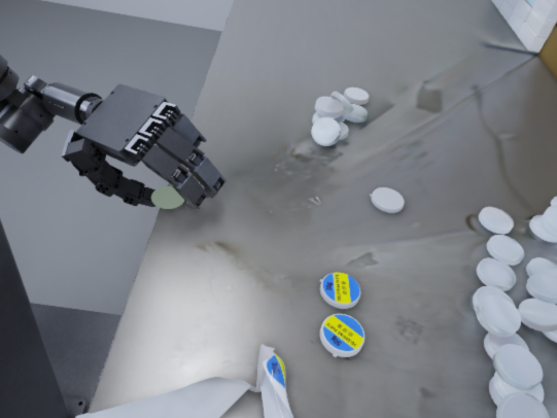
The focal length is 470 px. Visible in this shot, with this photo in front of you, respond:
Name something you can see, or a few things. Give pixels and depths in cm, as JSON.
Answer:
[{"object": "white backing strip", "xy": [166, 412], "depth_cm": 46.5}]

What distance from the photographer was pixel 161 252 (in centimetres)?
61.3

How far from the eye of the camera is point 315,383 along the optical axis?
0.517 m

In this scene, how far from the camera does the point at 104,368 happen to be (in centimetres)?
49.4

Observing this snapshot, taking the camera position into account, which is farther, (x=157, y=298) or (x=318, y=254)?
(x=318, y=254)

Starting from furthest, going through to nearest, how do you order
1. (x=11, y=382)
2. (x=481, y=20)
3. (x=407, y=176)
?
(x=481, y=20) → (x=407, y=176) → (x=11, y=382)

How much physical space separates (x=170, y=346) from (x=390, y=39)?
1.005m

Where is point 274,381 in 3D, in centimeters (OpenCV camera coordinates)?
(-0.4, 17.6, 48.8)

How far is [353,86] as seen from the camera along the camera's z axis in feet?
3.313

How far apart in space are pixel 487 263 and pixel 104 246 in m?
1.210

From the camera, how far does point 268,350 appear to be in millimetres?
519

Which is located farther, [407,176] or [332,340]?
[407,176]

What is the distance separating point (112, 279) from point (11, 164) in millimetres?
674

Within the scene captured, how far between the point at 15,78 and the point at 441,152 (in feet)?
2.358

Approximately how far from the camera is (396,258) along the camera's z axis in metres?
0.668

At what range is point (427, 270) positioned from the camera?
0.661 m

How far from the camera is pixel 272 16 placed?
1.214 m

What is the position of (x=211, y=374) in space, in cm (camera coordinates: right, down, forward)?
(-7.1, 17.6, 50.7)
